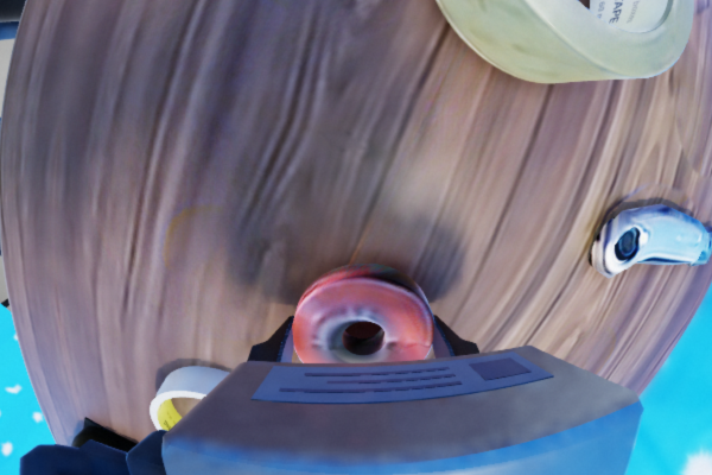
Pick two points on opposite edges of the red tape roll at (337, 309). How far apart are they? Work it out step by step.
Real size ≈ 6.2 cm
Edge pixels: (295, 313), (431, 313)
Size in pixels = 431 − 295 = 136 px
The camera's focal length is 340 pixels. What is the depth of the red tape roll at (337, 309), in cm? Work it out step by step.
Depth = focal length × real size / size in pixels = 340 × 6.2 / 136 = 15.5 cm
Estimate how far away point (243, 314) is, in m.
0.17
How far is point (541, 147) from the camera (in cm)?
15.3
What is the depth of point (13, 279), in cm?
17.5
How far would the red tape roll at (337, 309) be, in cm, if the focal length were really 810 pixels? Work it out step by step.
Depth = focal length × real size / size in pixels = 810 × 6.2 / 136 = 36.9 cm
